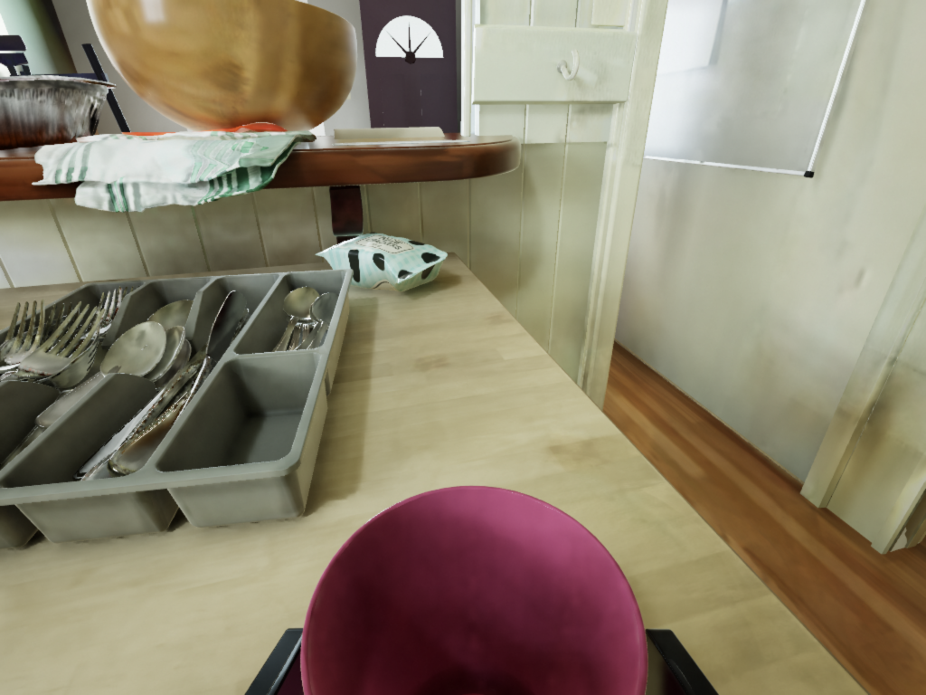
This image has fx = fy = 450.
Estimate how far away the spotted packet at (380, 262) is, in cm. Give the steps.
Actual size: about 13.8 cm
Edges: (323, 250), (437, 274)
Apparent size = sqrt((437 - 323)^2 + (274 - 250)^2) = 116 px
Depth = focal length * actual size / apparent size = 450 * 13.8 / 116 = 53.5 cm
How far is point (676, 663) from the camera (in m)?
0.10
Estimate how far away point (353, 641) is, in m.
0.12
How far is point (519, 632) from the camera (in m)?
0.15
